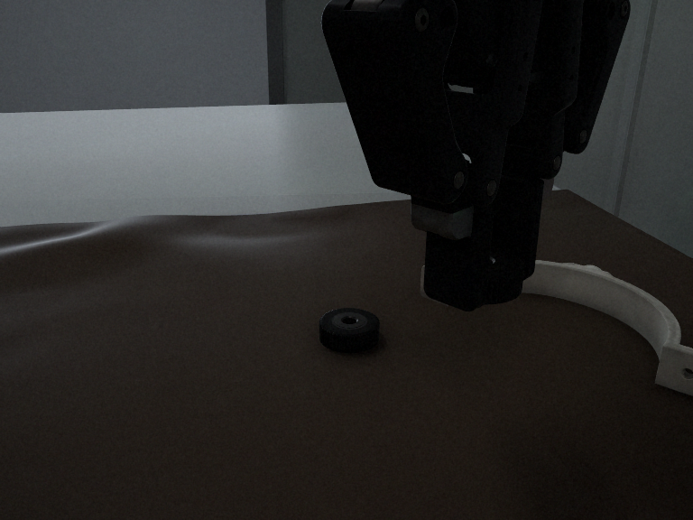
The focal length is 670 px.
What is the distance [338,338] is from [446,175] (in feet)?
0.518

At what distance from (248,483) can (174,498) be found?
26 mm

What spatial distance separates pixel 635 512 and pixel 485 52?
0.165 metres

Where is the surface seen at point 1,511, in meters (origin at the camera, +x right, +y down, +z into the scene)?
(-0.119, 0.087, 0.229)

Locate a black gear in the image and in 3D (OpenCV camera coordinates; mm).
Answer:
(352, 330), at (3, 35, 327)

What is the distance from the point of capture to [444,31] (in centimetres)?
16.7

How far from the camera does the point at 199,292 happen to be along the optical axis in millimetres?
387

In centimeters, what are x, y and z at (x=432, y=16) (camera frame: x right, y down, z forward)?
(2.1, -5.9, 16.0)

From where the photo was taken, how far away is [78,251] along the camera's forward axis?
1.402 ft

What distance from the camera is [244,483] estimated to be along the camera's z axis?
0.243 metres

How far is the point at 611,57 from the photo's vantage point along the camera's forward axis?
24.1 cm

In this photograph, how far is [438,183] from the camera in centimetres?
18.2

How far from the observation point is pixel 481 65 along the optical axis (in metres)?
0.190

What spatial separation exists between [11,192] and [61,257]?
0.194 meters

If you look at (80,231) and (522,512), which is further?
(80,231)

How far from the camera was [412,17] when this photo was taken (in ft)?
0.510

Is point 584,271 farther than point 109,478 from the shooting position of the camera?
Yes

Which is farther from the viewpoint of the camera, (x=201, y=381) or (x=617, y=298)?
(x=617, y=298)
